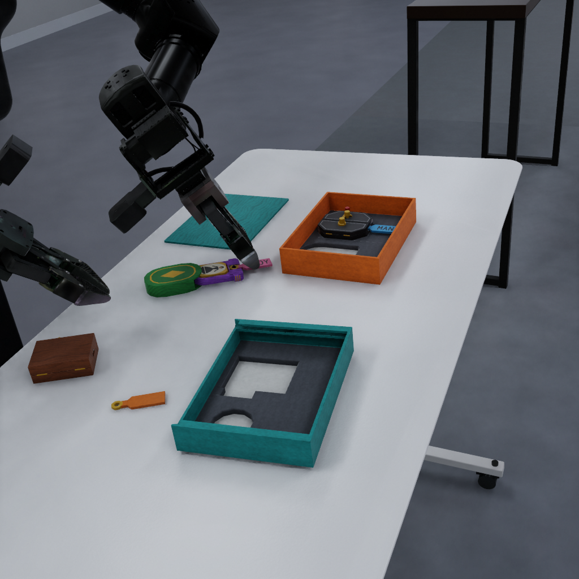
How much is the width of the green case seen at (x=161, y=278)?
86mm

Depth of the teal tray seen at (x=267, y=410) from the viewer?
889mm

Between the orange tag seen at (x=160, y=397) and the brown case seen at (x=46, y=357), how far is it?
179mm

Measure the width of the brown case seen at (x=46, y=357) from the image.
91mm

